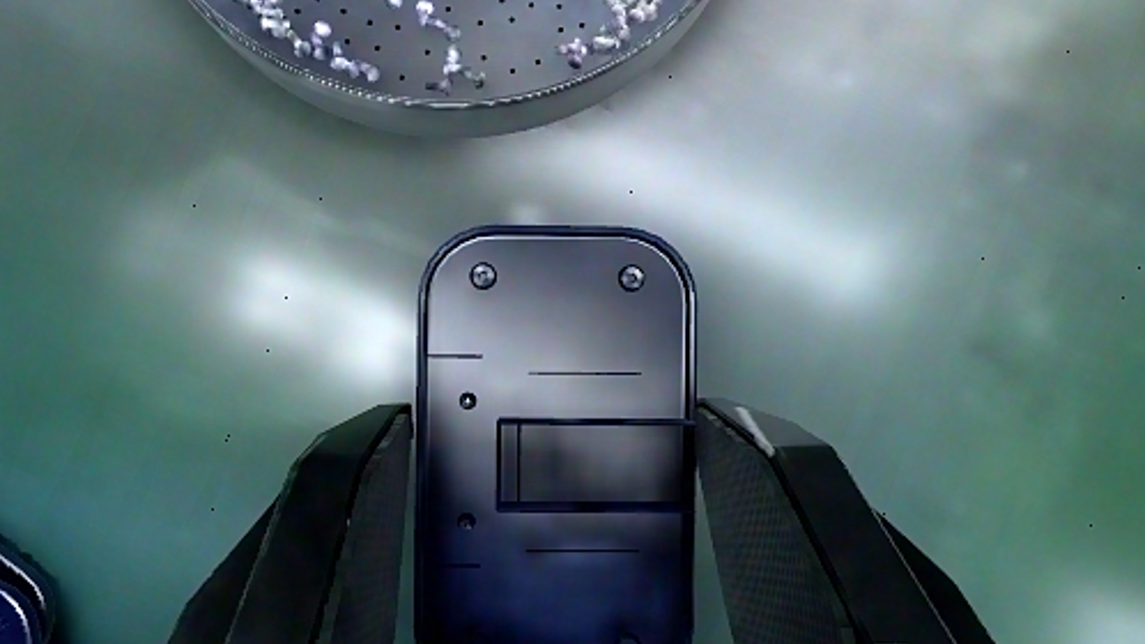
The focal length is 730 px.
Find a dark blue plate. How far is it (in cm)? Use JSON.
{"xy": [585, 596], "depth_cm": 10.8}
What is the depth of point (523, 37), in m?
0.133
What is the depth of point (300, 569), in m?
0.063
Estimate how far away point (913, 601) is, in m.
0.060
